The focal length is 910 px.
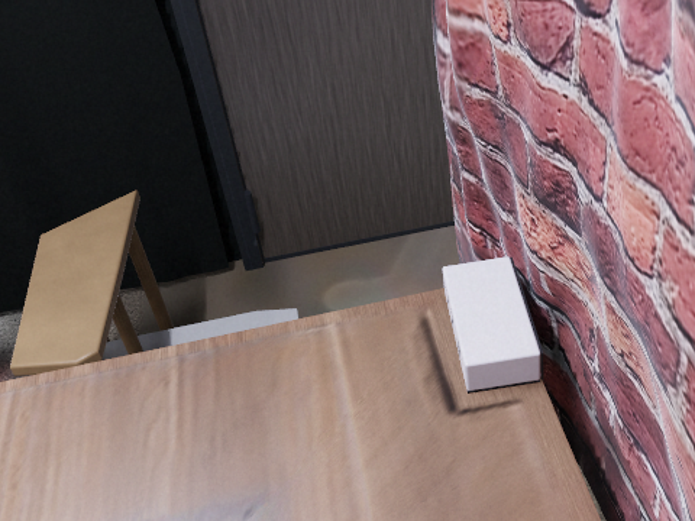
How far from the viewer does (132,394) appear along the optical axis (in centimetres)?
92.7

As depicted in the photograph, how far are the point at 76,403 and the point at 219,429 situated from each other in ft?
0.531

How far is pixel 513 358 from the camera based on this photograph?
836 mm

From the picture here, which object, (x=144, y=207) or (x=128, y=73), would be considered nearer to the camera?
(x=128, y=73)

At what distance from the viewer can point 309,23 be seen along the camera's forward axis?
198.9 centimetres

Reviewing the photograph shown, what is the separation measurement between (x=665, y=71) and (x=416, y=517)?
0.434 meters

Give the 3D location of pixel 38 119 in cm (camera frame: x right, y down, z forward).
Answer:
(-68.0, -31.1, 202.7)

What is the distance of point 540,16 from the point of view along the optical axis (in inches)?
26.79

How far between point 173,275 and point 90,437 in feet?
4.853

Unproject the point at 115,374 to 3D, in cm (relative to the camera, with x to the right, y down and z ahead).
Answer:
(-24.1, 11.8, 95.2)

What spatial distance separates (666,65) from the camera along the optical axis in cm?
50.9

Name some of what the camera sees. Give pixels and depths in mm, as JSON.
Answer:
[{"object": "white box", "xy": [472, 288], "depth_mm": 911}]

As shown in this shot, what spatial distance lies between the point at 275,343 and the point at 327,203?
4.489 ft

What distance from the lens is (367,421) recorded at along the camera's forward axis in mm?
855

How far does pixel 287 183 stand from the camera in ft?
7.364

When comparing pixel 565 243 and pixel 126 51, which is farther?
pixel 126 51

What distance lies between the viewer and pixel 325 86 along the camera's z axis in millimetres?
2089
